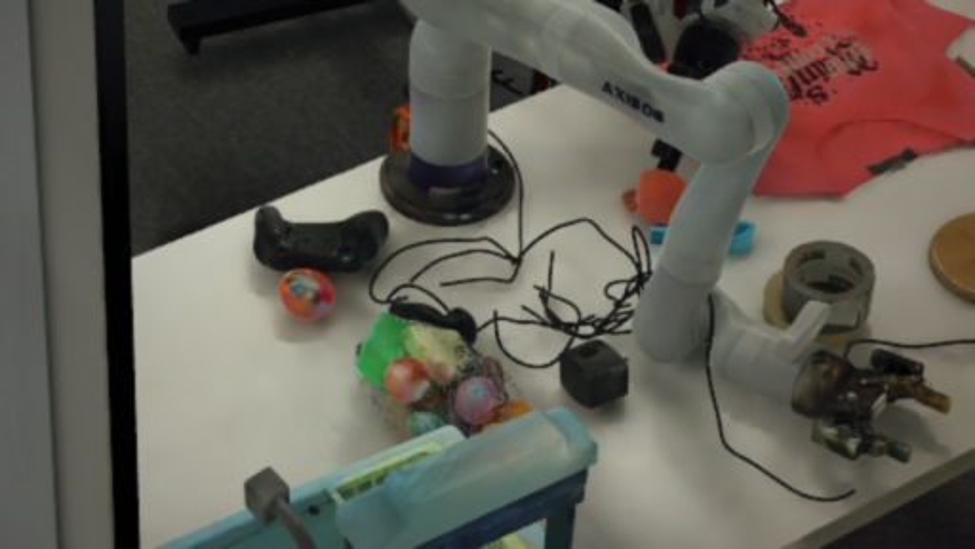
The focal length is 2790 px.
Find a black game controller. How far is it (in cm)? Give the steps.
Location: (280, 246)
Opposite edges: (253, 237), (384, 244)
Size in the image = √((384 − 253)² + (244 − 237)²) = 131 px
Actual size ≈ 14.9 cm
Distance = focal length × actual size / size in the image = 2790 × 14.9 / 131 = 317.3 cm
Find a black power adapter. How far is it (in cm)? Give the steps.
Location: (598, 372)
Opposite edges: (562, 386), (628, 359)
Size in the image = √((628 − 562)² + (386 − 359)²) = 71 px
Actual size ≈ 8.2 cm
Distance = focal length × actual size / size in the image = 2790 × 8.2 / 71 = 322.2 cm
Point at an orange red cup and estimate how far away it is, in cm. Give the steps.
Location: (659, 195)
Opposite edges: (641, 215), (666, 169)
Size in the image = √((666 − 641)² + (215 − 169)²) = 52 px
Actual size ≈ 6.1 cm
Distance = focal length × actual size / size in the image = 2790 × 6.1 / 52 = 327.3 cm
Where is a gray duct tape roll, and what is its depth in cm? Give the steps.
Location: (838, 269)
Opposite edges: (780, 280), (872, 294)
Size in the image = √((872 − 780)² + (294 − 280)²) = 93 px
Actual size ≈ 10.2 cm
Distance = focal length × actual size / size in the image = 2790 × 10.2 / 93 = 306.0 cm
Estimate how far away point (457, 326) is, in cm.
305.8
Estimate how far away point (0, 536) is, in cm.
241.5
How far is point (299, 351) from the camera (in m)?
3.09
